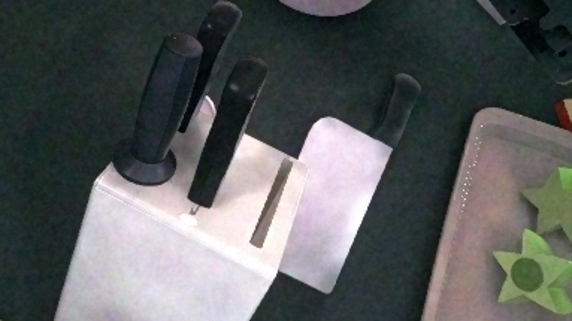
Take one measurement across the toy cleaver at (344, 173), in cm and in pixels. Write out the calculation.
Real size ≈ 5.4 cm
Edge pixels: (299, 153), (376, 188)
Size in pixels = √((376 − 299)² + (188 − 153)²) = 85 px
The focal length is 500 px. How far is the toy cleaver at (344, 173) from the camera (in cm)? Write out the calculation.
Distance = focal length × real size ÷ size in pixels = 500 × 5.4 ÷ 85 = 31.8 cm
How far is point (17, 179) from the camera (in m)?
0.299
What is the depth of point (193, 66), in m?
0.153
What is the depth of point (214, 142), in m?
0.161
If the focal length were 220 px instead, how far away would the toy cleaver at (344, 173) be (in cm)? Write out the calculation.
Distance = focal length × real size ÷ size in pixels = 220 × 5.4 ÷ 85 = 14.0 cm
